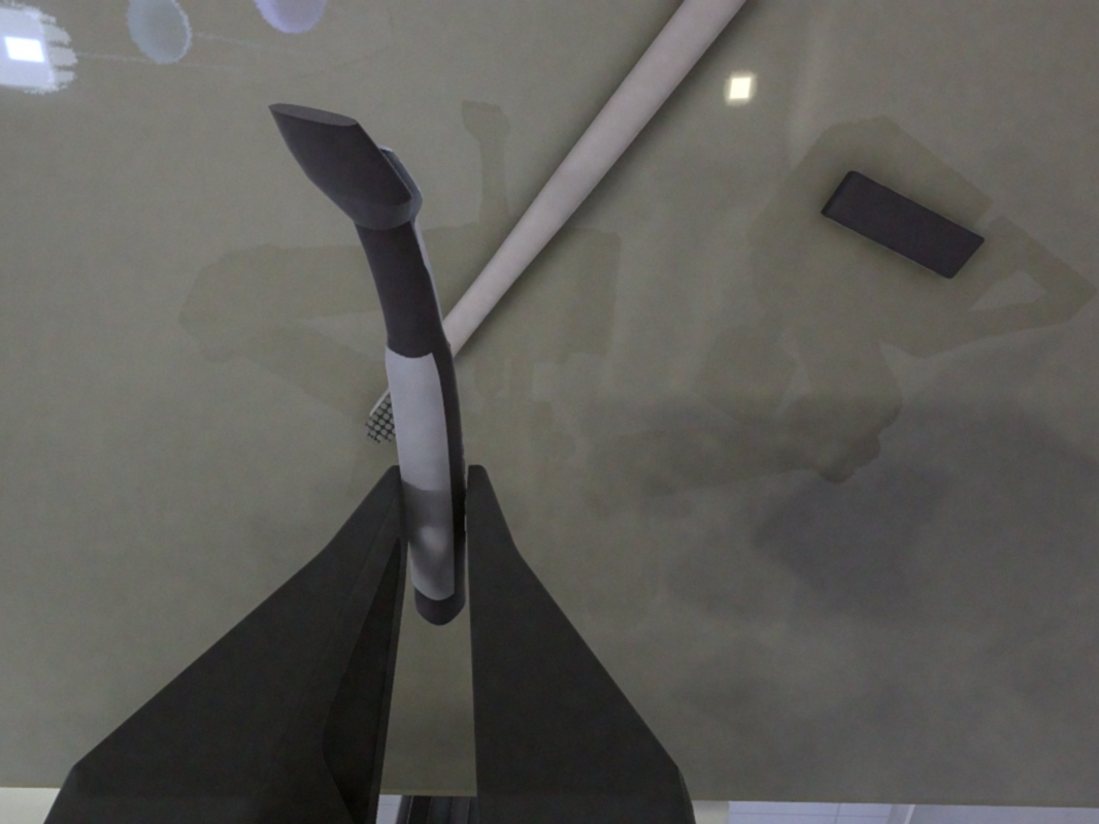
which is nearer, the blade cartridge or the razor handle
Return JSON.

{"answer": "razor handle"}

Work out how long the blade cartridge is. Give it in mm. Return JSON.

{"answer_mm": 39}

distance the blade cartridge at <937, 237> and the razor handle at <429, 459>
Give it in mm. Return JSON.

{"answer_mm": 138}

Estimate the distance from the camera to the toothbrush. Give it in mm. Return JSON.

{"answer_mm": 134}

